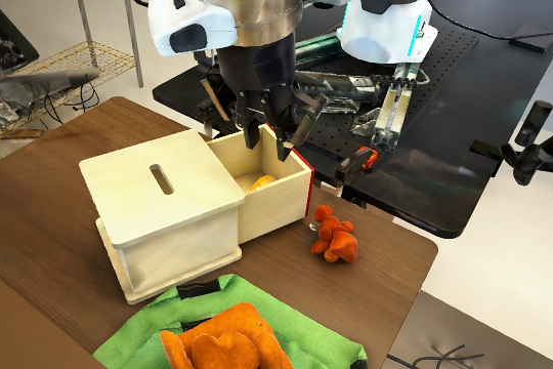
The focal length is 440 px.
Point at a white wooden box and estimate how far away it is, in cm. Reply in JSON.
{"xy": [154, 248], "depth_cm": 48.3}
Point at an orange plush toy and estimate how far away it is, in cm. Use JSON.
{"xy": [335, 240], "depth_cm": 54.8}
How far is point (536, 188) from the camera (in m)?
1.801
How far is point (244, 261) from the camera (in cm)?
56.9
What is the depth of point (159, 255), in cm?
49.5
